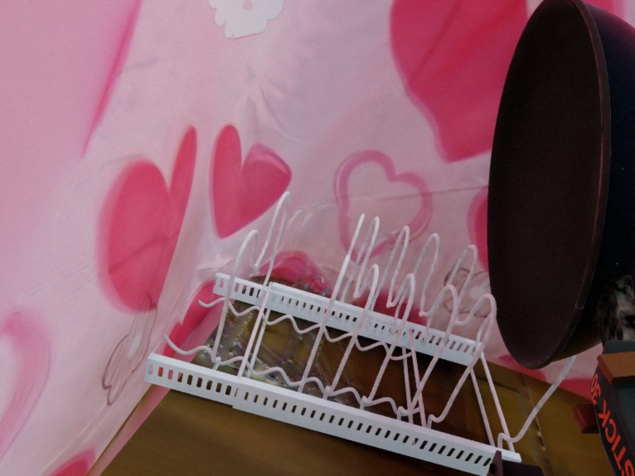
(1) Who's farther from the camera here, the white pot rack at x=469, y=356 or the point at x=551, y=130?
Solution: white pot rack at x=469, y=356
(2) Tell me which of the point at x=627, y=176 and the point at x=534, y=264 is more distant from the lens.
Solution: point at x=534, y=264
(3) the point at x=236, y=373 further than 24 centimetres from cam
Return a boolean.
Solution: True
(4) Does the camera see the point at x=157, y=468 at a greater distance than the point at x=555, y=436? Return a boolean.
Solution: False
